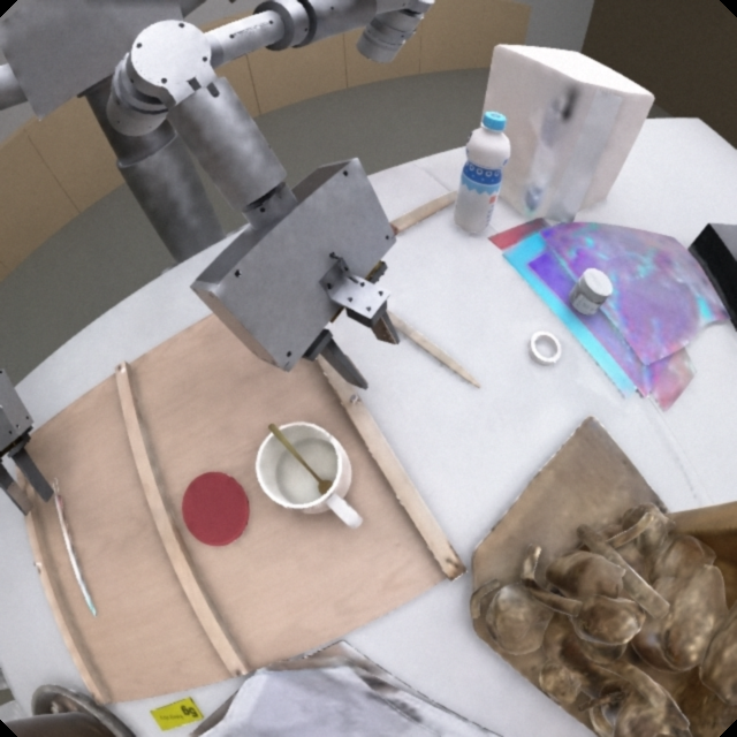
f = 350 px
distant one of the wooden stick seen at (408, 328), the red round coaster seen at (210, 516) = wooden stick
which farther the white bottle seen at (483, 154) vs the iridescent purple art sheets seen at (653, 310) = iridescent purple art sheets
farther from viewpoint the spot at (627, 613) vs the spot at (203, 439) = spot at (203, 439)
